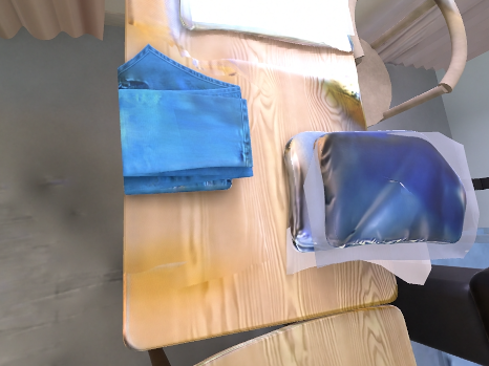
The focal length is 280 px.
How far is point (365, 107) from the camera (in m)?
1.13
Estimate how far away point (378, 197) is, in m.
0.57
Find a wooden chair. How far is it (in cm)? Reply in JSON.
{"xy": [380, 82], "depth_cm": 118.3}
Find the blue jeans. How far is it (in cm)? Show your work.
Location: (168, 140)
Endpoints: (119, 120), (247, 113)
Size in pixels = sqrt((247 - 119)^2 + (120 - 113)^2) = 128 px
Physical size: about 23.7 cm
Distance from the camera = focal length * physical size / size in pixels = 280 * 23.7 / 128 = 51.8 cm
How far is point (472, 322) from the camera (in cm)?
58.3
